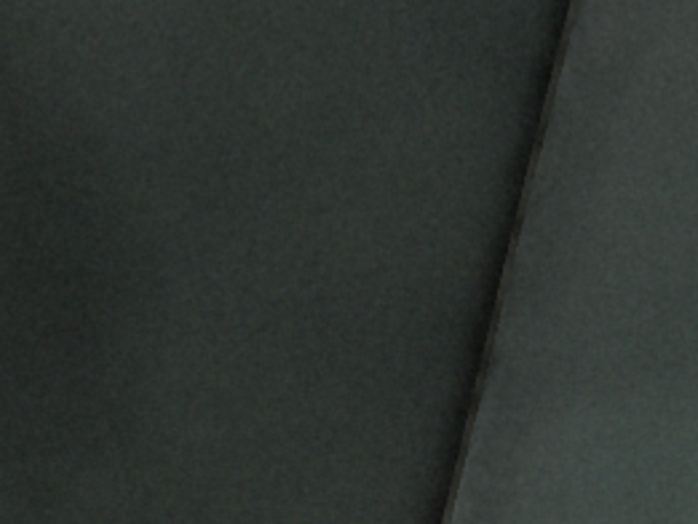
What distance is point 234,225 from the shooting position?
0.376 ft

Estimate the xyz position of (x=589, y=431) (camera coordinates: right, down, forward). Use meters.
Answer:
(0.014, 0.010, 0.123)

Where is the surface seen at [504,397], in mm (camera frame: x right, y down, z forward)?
(9, 8, 121)

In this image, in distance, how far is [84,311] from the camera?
0.385 feet

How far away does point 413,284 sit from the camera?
11.8 centimetres

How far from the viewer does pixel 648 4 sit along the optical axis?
106 millimetres

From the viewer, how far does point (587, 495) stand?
0.412 ft

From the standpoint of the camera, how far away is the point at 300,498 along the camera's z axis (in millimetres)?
126

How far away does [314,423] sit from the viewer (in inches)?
4.85

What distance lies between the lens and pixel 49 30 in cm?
10.7

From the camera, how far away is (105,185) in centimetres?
11.2

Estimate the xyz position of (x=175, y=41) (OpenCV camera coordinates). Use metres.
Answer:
(-0.009, -0.012, 0.107)
